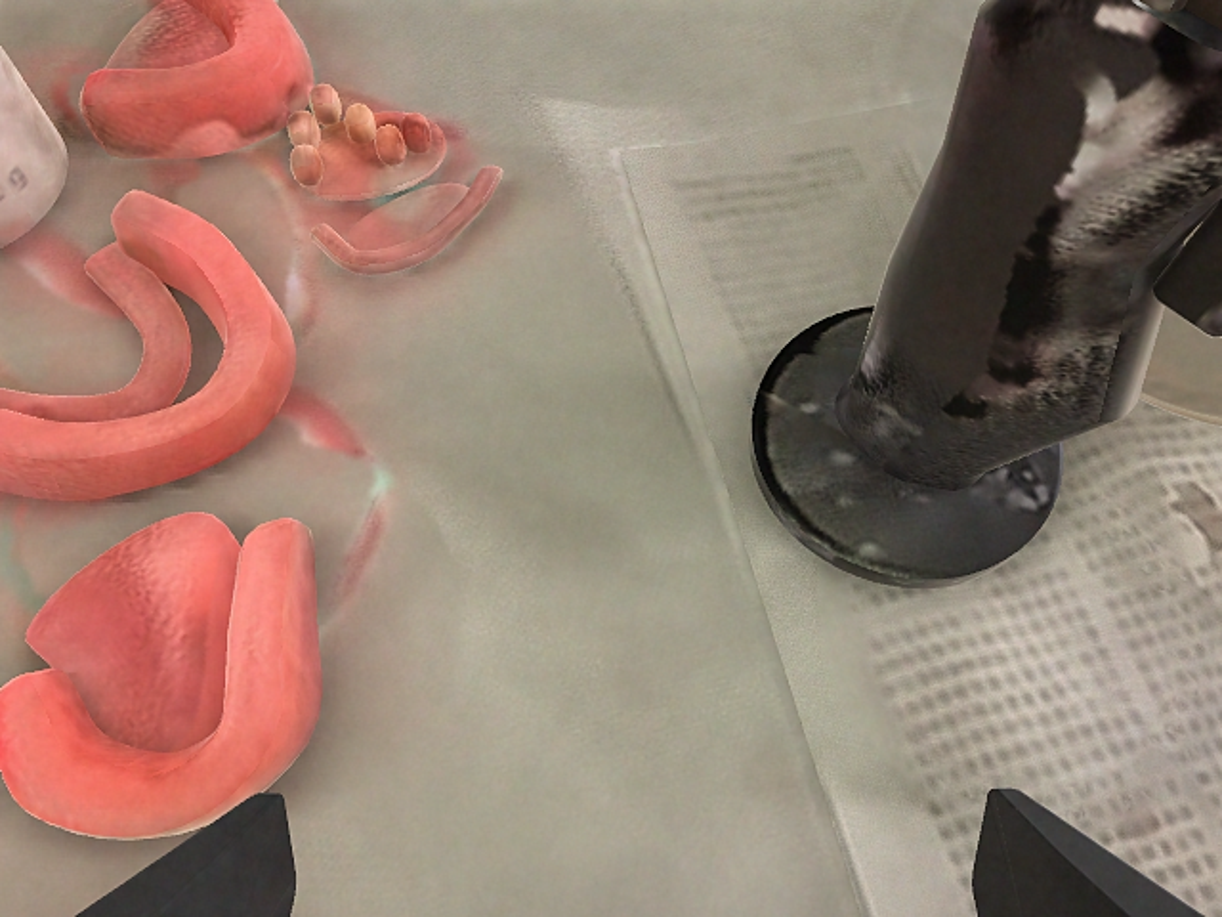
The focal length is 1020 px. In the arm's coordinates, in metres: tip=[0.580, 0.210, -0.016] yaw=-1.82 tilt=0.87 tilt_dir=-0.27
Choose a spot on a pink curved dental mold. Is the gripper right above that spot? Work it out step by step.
Pink curved dental mold: at (176, 679)
Going straight down, the gripper lands at: (623, 879)
Gap right in the picture: about -0.080 m
Gap up in the picture: about 0.031 m
Picture right, in the arm's axes = (cos(yaw), sin(yaw)) = (cos(-1.82), sin(-1.82)) = (-0.247, -0.969)
Picture up, in the arm's axes = (-sin(yaw), cos(yaw)) = (0.969, -0.247)
Move = gap right * picture right + gap up * picture up = -0.080 * (-0.247, -0.969) + 0.031 * (0.969, -0.247) = (0.050, 0.070) m
Target = tip + move = (0.580, 0.210) + (0.050, 0.070) = (0.630, 0.280) m
Length of the move = sqrt(0.050^2 + 0.070^2) = 0.086 m
Lined up (within 0.02 m)? 0.086 >= 0.02, so no
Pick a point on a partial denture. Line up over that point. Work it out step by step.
Partial denture: at (396, 138)
Going straight down, the gripper lands at: (623, 879)
Gap right in the picture: about -0.055 m
Gap up in the picture: about 0.155 m
Picture right, in the arm's axes = (cos(yaw), sin(yaw)) = (cos(-1.82), sin(-1.82)) = (-0.247, -0.969)
Picture up, in the arm's axes = (-sin(yaw), cos(yaw)) = (0.969, -0.247)
Move = gap right * picture right + gap up * picture up = -0.055 * (-0.247, -0.969) + 0.155 * (0.969, -0.247) = (0.164, 0.015) m
Target = tip + move = (0.580, 0.210) + (0.164, 0.015) = (0.744, 0.225) m
Length of the move = sqrt(0.164^2 + 0.015^2) = 0.165 m
Lined up before the move (within 0.02 m)? 0.165 >= 0.02, so no
